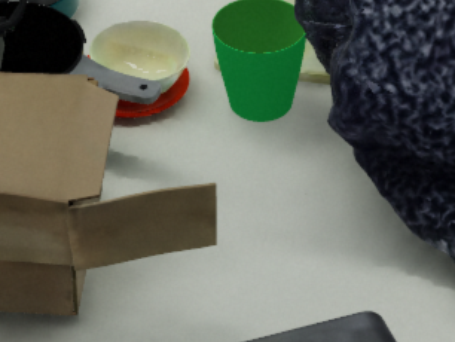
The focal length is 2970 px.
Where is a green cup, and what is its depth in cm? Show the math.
Location: (266, 81)
Endpoints: (220, 68), (304, 47)
Size in pixels = sqrt((304 - 220)**2 + (68 - 47)**2) = 87 px
Real size ~ 7.0 cm
Depth = focal length * real size / size in pixels = 2970 * 7.0 / 87 = 239.0 cm
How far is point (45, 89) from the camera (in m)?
2.291
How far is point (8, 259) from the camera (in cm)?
221.5
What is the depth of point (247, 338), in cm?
221.7
